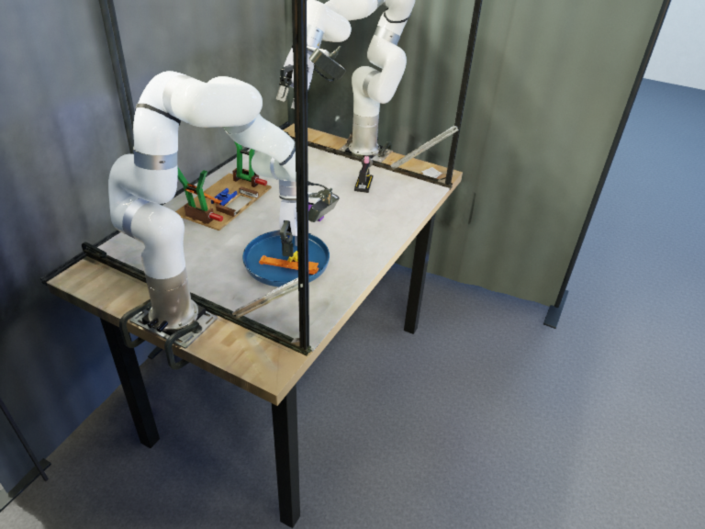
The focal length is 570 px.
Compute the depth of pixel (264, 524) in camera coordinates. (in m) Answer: 1.87
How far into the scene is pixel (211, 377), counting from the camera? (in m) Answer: 2.35
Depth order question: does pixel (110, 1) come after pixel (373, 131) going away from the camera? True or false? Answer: false
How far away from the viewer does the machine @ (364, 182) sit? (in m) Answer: 1.98
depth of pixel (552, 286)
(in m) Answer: 2.70
